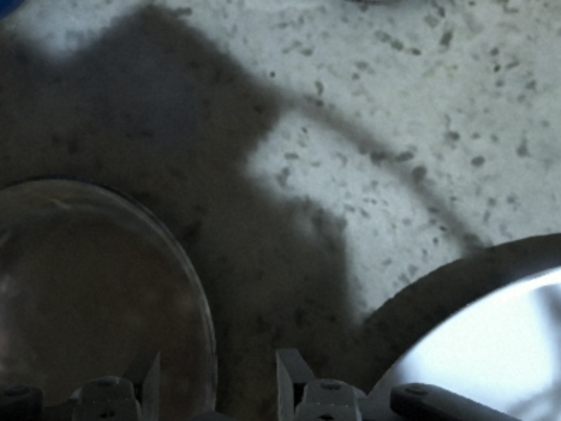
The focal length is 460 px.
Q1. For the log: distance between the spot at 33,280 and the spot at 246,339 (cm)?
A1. 9.5 cm

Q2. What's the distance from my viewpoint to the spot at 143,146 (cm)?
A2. 19.2 cm

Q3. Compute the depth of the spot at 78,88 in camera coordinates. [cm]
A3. 19.8 cm

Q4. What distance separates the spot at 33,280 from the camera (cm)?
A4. 19.1 cm

